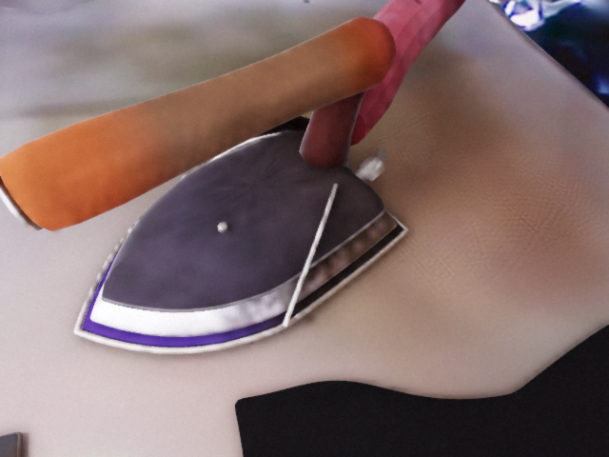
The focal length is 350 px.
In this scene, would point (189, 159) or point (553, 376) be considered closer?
point (189, 159)

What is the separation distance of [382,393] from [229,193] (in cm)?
15.3

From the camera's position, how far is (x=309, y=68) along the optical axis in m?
0.172

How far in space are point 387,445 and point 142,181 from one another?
0.184 meters

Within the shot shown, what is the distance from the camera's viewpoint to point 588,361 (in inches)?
8.69

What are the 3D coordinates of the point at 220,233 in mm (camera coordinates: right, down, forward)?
(-50, 3, 208)

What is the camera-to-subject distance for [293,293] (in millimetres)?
229

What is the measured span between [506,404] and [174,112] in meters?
0.237

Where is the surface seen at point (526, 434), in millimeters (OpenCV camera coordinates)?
(124, 115, 197)

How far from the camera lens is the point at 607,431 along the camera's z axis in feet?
0.653

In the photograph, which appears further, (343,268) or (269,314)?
(343,268)

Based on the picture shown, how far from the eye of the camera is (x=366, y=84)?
0.644 ft

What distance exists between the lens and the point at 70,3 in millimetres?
474

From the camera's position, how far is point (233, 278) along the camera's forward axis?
208 mm

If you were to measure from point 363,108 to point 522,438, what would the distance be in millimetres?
218

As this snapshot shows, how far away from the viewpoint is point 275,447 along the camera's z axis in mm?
190

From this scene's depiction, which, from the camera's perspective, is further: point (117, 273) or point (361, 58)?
point (117, 273)
